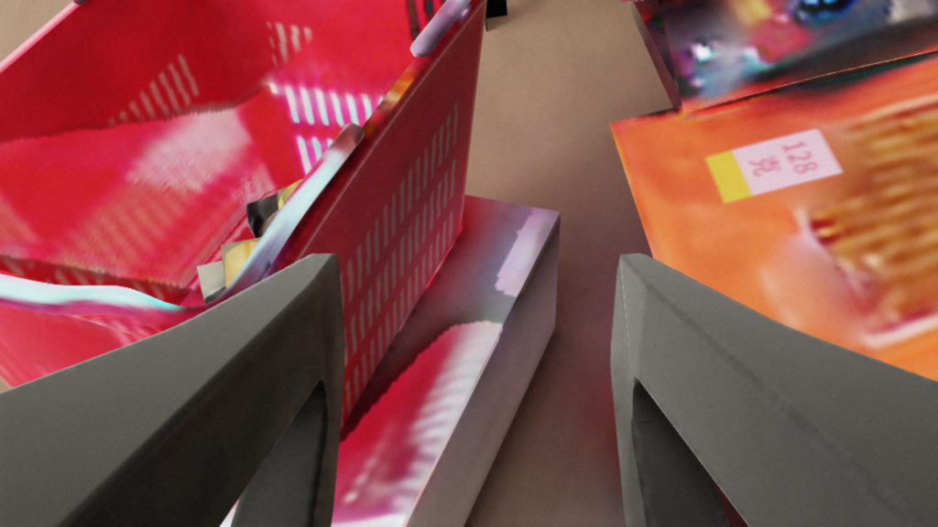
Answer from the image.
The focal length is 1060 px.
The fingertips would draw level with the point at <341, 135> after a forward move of 37.4cm.
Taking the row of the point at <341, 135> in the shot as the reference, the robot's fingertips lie below it.
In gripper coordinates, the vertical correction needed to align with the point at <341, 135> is 15.1cm down.
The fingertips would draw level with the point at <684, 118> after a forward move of 22.8cm.
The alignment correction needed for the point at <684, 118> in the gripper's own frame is 7.0cm right and 7.8cm down.
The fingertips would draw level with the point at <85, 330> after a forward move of 32.2cm.
